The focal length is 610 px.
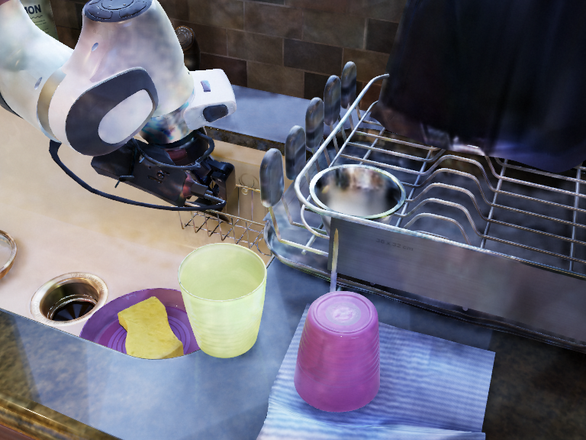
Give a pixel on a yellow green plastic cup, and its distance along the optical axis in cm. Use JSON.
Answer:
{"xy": [211, 304], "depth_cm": 50.5}

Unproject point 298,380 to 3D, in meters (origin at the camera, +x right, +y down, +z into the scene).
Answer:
(0.005, 0.138, 0.522)

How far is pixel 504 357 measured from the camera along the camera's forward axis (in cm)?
56.9

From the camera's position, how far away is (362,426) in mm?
493

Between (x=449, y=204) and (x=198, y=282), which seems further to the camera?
(x=449, y=204)

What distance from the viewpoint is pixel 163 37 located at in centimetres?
64.6

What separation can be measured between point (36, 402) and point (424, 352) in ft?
1.14

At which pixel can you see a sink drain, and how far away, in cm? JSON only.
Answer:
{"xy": [68, 289], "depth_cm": 98.8}

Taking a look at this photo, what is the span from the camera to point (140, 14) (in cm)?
61.5

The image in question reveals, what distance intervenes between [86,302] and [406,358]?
621 millimetres

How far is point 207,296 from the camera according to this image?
586mm

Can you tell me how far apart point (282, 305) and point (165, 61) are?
291 mm

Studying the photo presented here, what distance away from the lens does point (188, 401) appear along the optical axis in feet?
1.73

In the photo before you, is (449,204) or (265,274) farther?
(449,204)

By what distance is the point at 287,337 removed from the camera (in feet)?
1.92

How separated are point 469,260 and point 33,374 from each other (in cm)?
39.9

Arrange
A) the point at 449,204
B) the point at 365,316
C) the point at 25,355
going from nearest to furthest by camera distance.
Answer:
the point at 365,316
the point at 25,355
the point at 449,204

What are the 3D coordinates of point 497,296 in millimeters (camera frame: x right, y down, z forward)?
(178, 66, 528)

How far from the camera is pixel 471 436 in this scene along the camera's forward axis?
45.7cm
